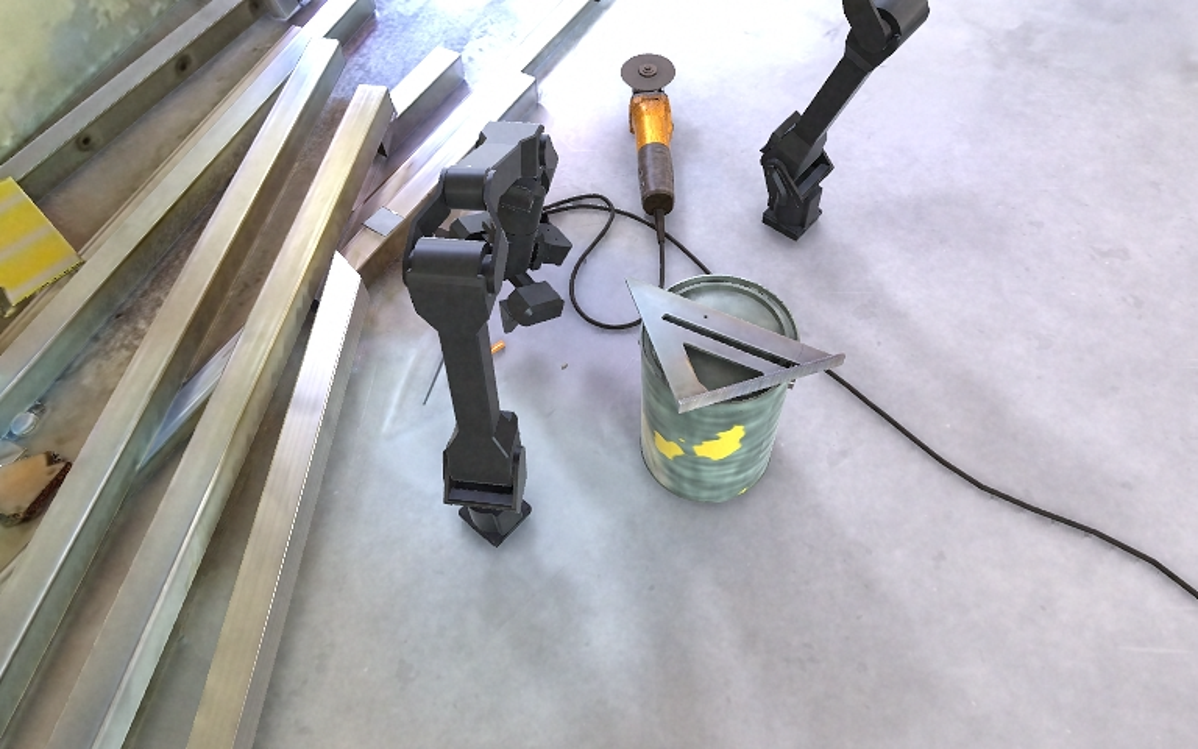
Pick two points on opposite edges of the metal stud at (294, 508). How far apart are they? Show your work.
Real size ≈ 6.1 cm
Edge pixels: (260, 499), (313, 514)
Size in pixels = √((313 - 260)² + (514 - 499)²) = 55 px
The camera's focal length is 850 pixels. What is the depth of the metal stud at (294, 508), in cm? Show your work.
Distance = focal length · real size / size in pixels = 850 · 6.1 / 55 = 94.3 cm
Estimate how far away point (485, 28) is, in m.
1.561
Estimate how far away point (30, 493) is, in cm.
106.8
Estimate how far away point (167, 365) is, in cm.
109.1
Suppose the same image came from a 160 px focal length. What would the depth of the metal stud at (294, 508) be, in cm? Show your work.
Distance = focal length · real size / size in pixels = 160 · 6.1 / 55 = 17.7 cm
